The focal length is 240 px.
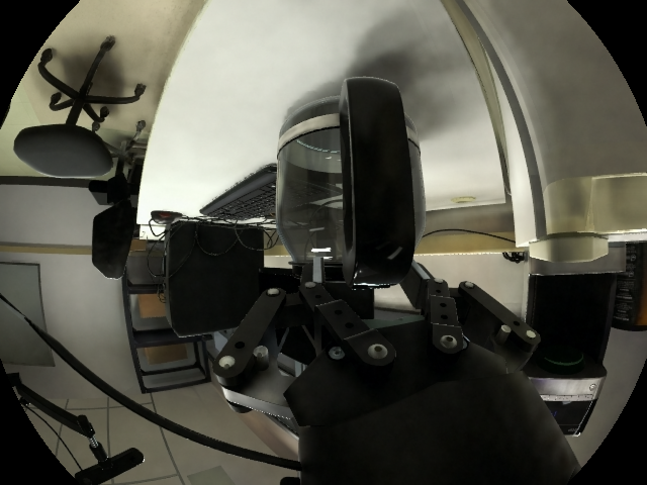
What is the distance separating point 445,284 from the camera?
0.118 metres

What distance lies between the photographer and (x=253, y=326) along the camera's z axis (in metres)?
0.088

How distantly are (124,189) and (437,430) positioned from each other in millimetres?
1448

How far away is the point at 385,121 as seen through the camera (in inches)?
4.29

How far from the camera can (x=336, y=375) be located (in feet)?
0.221

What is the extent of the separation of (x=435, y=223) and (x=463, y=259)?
6.09 inches

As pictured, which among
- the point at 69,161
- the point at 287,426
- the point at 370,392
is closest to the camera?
the point at 370,392

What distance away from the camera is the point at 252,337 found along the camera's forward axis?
0.082 meters

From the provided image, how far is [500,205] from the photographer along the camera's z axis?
577mm

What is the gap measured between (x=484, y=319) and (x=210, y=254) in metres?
0.999

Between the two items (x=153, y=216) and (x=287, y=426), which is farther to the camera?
(x=287, y=426)

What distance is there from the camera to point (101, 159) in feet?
2.019

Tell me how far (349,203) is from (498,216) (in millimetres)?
670

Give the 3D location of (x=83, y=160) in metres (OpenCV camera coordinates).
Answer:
(-0.957, -0.328, 0.550)

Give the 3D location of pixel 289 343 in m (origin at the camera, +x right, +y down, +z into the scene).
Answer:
(-0.122, 0.362, 0.793)

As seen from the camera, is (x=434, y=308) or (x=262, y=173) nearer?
(x=434, y=308)

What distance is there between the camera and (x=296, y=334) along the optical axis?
76.3 cm
